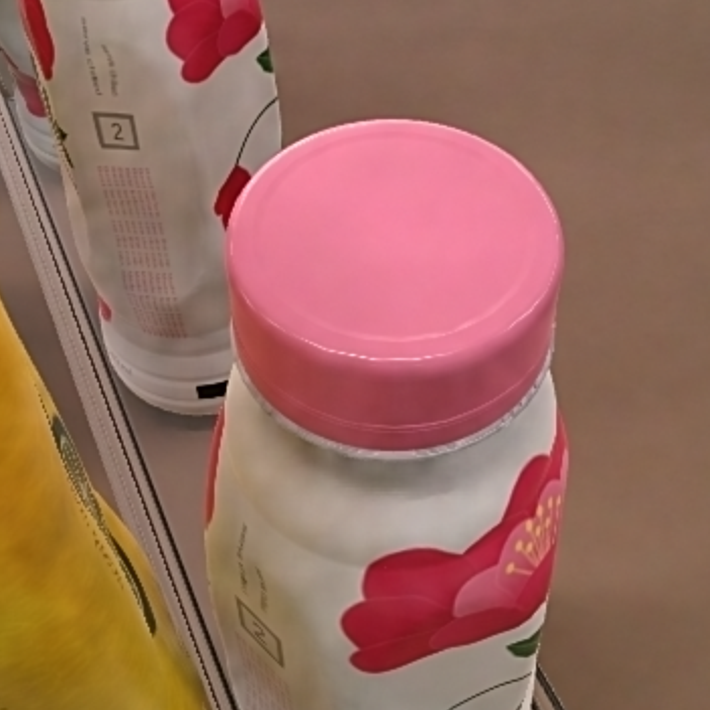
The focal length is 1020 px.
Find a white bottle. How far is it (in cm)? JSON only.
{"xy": [106, 13], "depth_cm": 22.0}
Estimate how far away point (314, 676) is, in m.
0.155
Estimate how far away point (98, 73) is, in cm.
23.0
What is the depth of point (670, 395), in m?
0.339
